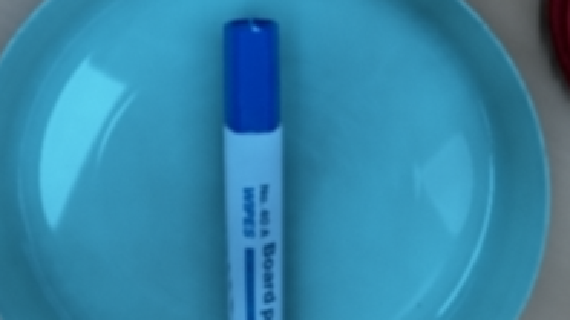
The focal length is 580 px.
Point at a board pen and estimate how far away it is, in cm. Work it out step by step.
Location: (248, 256)
Edges: (226, 257), (283, 257)
Size in pixels = 283 − 226 = 57 px
Physical size ≈ 1.8 cm
Depth = focal length × physical size ÷ size in pixels = 580 × 1.8 ÷ 57 = 18.3 cm
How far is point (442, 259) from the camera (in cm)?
20.2
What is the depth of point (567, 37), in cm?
17.5
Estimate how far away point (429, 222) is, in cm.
19.8
